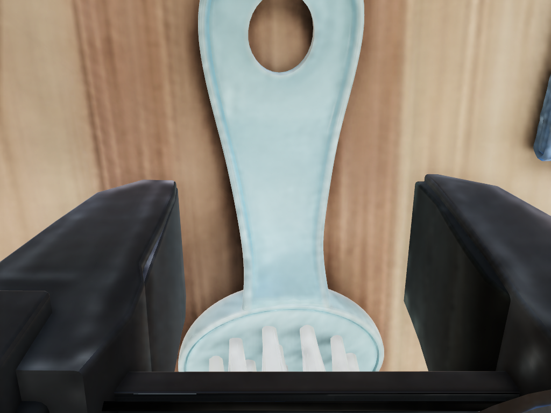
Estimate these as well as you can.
The camera sees the light blue brush @ (281, 221) at a depth of 11 cm.
In the real scene, the surface at (105, 227) and the light blue brush @ (281, 221) are separated by 4 cm, point to point.
Judging by eye, the surface at (37, 172) is 12 cm from the camera.
The estimated depth of the surface at (521, 170) from the camera is 11 cm.
